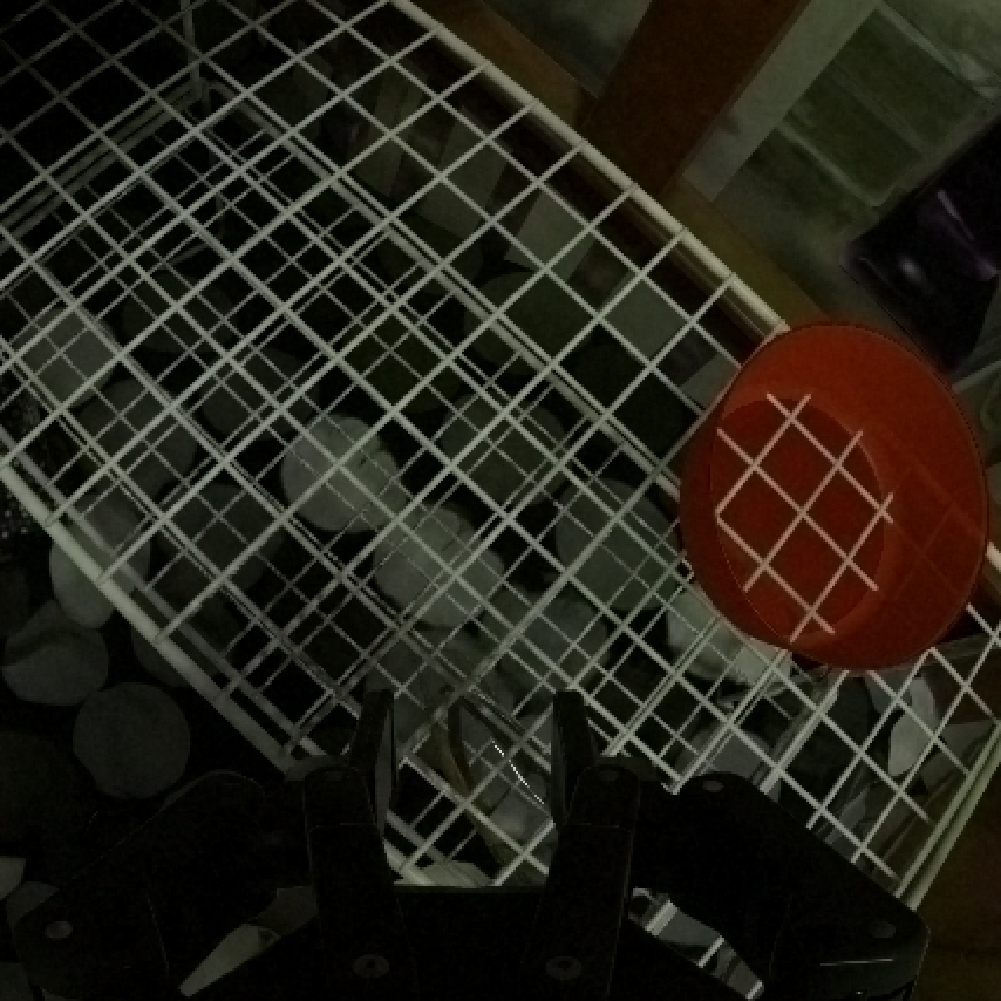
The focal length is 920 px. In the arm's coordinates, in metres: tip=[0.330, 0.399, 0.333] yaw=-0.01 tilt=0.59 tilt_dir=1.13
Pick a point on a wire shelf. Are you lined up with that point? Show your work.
Wire shelf: at (235, 716)
Where the gripper would land: (313, 744)
Gap right in the picture: about -0.055 m
Gap up in the picture: about 0.003 m
Picture right, in the arm's axes = (cos(yaw), sin(yaw)) = (cos(-0.01), sin(-0.01)) = (1.000, -0.010)
Picture up, in the arm's axes = (-sin(yaw), cos(yaw)) = (0.010, 1.000)
Move = gap right * picture right + gap up * picture up = -0.055 * (1.000, -0.010) + 0.003 * (0.010, 1.000) = (-0.055, 0.004) m
New position = tip + move = (0.330, 0.399) + (-0.055, 0.004) = (0.275, 0.403) m
Distance to move = sqrt((-0.055)^2 + 0.004^2) = 0.055 m
Lined up (within 0.02 m)? 0.055 >= 0.02, so no
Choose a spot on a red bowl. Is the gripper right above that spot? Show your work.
Red bowl: at (917, 584)
Where the gripper would land: (313, 744)
Gap right in the picture: about 0.187 m
Gap up in the picture: about 0.049 m
Picture right, in the arm's axes = (cos(yaw), sin(yaw)) = (cos(-0.01), sin(-0.01)) = (1.000, -0.010)
Picture up, in the arm's axes = (-sin(yaw), cos(yaw)) = (0.010, 1.000)
Move = gap right * picture right + gap up * picture up = 0.187 * (1.000, -0.010) + 0.049 * (0.010, 1.000) = (0.187, 0.047) m
New position = tip + move = (0.330, 0.399) + (0.187, 0.047) = (0.517, 0.446) m
Distance to move = sqrt(0.187^2 + 0.047^2) = 0.193 m
Lined up (within 0.02 m)? 0.193 >= 0.02, so no
